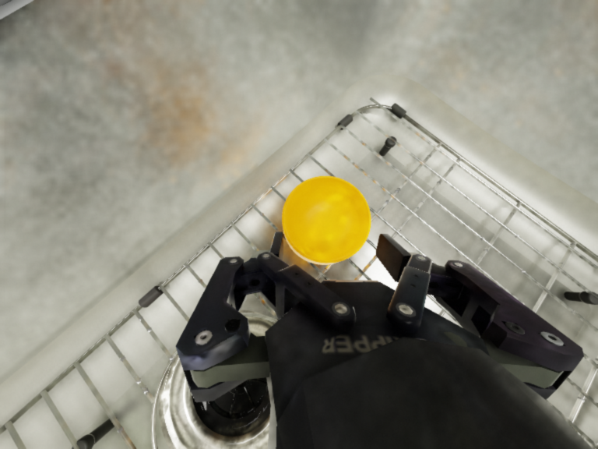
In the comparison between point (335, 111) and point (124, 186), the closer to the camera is point (124, 186).
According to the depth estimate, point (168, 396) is 0.171 m from the camera.
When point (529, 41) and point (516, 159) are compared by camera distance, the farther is point (516, 159).
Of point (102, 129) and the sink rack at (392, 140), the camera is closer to point (102, 129).
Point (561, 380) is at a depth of 0.069 m.
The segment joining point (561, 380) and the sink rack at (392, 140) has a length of 0.206 m.
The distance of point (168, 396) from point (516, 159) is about 0.413 m.
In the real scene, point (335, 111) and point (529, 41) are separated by 0.153 m, point to point.
